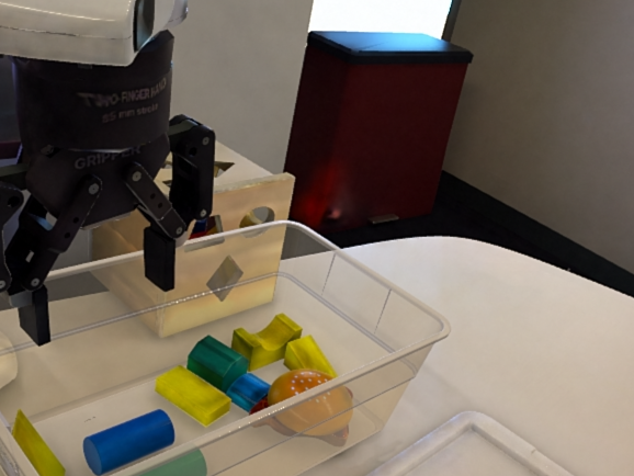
the blue cylinder physical width (mm) = 29
depth order the blue cylinder vs the flat yellow block at (183, 391) - farther = flat yellow block
the dark green block at (211, 355) distance from lens (mm) = 593
the blue cylinder max extent (mm) = 66
